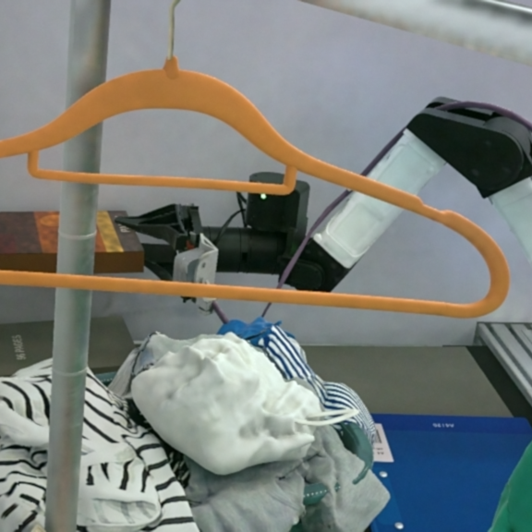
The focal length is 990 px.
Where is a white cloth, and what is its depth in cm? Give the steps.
Location: (228, 405)
Opposite edges: (157, 362), (306, 454)
Span in the image = √((306 − 157)² + (454 − 362)²) = 175 px
Real span ≈ 15.5 cm
Depth = focal length × real span / span in the image = 990 × 15.5 / 175 = 87.7 cm
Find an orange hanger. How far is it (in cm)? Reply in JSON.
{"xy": [120, 91], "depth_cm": 54.4}
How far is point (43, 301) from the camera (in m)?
1.31
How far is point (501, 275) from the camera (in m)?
0.58
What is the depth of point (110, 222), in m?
1.22
